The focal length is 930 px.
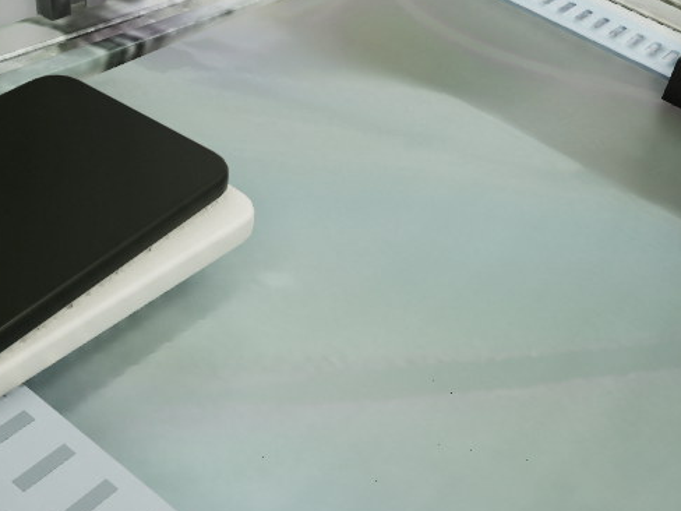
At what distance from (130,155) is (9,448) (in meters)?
0.092

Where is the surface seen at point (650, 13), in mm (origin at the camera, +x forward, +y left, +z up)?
(491, -167, 130)

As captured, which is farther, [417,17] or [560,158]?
[417,17]

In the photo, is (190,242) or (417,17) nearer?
(190,242)

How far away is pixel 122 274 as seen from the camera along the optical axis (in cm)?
24.6

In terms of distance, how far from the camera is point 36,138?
0.887 feet

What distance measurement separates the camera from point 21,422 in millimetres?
221

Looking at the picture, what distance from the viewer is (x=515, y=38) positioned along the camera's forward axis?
450 millimetres

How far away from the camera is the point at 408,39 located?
435mm

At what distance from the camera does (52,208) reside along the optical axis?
0.249 meters

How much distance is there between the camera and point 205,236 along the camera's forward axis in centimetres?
26.1

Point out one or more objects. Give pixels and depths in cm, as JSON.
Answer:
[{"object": "black phone", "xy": [56, 204], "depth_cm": 25.1}, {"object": "white phone", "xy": [59, 339], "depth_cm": 23.0}]

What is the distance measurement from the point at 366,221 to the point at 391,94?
0.087 metres

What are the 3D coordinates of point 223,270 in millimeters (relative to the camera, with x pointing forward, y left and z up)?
(307, 38, -5)

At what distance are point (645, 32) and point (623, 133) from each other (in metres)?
0.097

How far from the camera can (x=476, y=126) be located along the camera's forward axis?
0.389 meters

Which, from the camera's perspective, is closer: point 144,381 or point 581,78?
point 144,381

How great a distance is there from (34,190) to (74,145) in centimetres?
2.2
